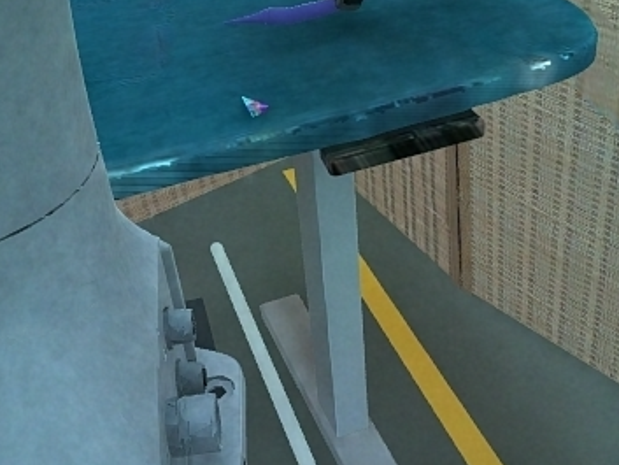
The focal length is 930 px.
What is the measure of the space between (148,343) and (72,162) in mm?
74

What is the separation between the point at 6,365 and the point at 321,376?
1026 millimetres

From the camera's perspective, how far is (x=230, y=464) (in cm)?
39.1

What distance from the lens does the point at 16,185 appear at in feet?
0.991

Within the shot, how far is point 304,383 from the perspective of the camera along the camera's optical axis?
1.429 meters

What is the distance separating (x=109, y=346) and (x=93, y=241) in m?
0.038

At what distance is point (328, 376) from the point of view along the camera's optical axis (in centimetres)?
127.7

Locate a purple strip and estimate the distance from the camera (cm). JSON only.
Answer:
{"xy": [272, 18], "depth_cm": 72.9}

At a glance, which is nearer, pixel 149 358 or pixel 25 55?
pixel 25 55

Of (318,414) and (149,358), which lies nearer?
(149,358)

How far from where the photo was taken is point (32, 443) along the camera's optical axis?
1.006 feet

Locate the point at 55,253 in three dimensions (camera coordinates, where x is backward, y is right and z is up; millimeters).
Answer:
(-321, -87, -7)

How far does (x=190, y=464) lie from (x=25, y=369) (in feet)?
0.341

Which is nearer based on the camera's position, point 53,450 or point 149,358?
point 53,450

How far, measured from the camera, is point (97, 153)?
0.345 metres

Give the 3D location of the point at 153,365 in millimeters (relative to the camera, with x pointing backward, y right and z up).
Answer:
(-346, -58, -49)

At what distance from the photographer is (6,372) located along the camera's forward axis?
1.023ft

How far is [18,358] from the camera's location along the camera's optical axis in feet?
1.030
